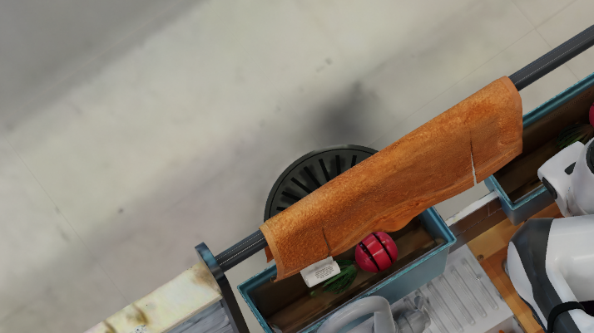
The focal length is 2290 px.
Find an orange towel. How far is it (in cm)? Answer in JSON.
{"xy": [363, 201], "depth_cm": 254.2}
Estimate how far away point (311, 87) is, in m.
3.732
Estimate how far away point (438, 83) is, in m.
3.726
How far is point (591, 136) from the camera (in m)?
2.912
